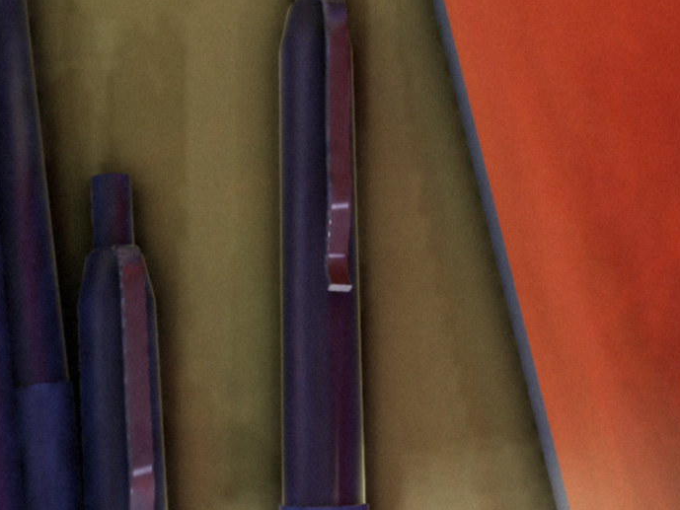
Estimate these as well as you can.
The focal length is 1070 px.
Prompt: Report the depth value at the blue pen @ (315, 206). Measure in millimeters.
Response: 156 mm or so.

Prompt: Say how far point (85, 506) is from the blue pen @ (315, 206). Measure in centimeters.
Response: About 5.3 cm.

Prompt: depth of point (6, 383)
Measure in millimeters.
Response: I'd say 147 mm.

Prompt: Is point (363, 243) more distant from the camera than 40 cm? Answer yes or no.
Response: No.

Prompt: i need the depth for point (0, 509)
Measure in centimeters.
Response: Around 14.2 cm.

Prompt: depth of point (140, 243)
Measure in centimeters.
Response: About 16.5 cm.

